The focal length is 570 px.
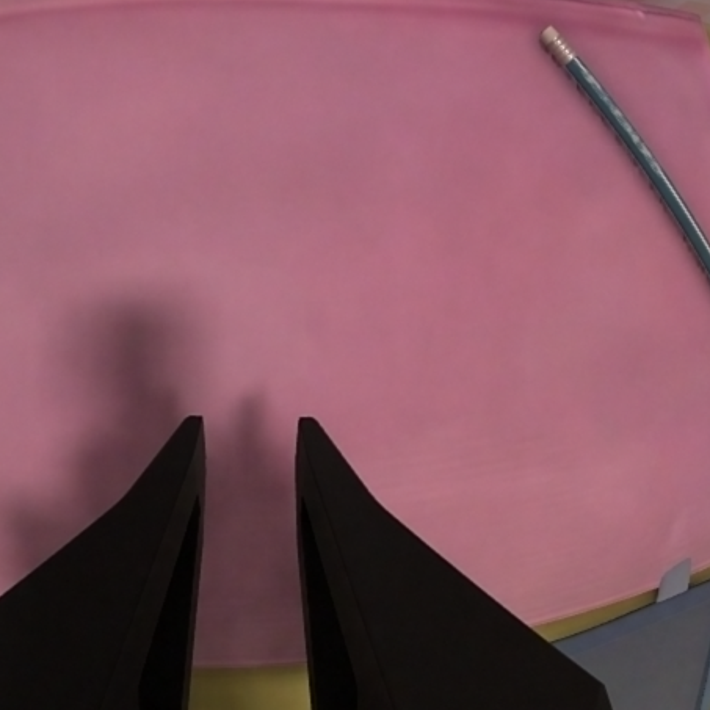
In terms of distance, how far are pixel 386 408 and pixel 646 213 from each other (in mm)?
121

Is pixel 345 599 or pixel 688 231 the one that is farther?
pixel 688 231

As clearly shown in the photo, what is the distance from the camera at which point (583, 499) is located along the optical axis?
0.604ft

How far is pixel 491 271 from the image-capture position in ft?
0.583

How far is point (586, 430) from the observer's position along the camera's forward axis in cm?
18.4

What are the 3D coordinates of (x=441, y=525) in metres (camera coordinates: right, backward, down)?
(0.028, -0.175, 0.055)

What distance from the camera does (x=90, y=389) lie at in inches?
6.16

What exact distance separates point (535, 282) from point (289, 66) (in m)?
0.107

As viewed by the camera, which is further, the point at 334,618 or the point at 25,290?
the point at 25,290

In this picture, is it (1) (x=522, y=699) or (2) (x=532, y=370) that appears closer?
(1) (x=522, y=699)

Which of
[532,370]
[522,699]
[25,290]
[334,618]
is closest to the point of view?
[522,699]

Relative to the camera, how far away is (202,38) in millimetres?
161

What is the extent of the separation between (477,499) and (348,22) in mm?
163

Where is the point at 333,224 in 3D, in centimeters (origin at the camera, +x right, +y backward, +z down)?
(-0.6, -16.9, -3.9)

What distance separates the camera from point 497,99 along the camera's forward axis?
17.8 cm

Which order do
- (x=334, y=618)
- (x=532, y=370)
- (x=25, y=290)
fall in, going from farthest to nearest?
(x=532, y=370) → (x=25, y=290) → (x=334, y=618)

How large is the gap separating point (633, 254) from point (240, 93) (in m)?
0.149

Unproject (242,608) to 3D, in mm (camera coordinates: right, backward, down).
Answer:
(-33, -164, 81)

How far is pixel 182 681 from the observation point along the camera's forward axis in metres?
0.080

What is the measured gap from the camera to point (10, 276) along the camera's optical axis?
15.0 cm

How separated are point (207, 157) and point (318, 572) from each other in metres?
0.126

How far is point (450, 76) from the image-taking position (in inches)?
6.90

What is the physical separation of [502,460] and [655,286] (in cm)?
8.7
